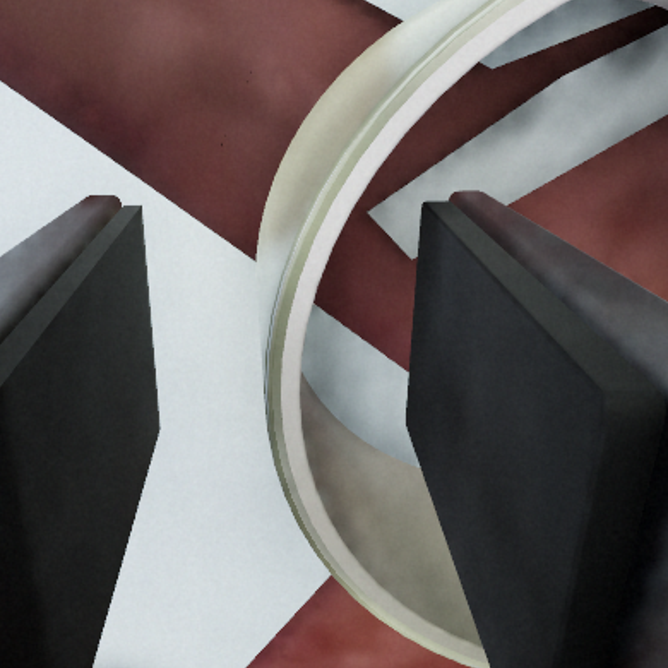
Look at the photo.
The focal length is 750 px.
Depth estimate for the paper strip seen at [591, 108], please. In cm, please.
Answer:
11.7 cm
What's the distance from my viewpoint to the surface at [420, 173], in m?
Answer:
0.121 m
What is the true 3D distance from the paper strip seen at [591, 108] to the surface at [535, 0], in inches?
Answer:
2.2 in
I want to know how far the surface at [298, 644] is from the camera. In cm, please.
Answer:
15.2 cm
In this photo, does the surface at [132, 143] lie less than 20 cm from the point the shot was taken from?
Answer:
yes
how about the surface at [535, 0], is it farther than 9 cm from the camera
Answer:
no
